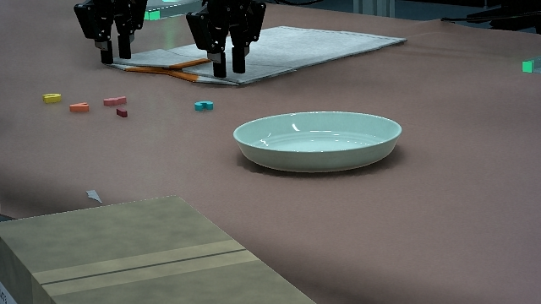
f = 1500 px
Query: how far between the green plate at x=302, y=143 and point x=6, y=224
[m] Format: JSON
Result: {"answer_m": 0.69}
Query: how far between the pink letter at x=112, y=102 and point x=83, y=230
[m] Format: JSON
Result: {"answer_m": 0.93}
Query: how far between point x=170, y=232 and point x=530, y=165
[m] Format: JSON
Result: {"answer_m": 0.66}
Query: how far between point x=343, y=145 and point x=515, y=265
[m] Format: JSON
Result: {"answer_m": 0.48}
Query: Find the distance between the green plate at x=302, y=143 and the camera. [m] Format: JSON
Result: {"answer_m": 1.84}
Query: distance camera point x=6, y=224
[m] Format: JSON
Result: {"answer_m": 1.20}
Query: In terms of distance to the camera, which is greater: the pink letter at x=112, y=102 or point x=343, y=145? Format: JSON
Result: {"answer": "pink letter at x=112, y=102"}
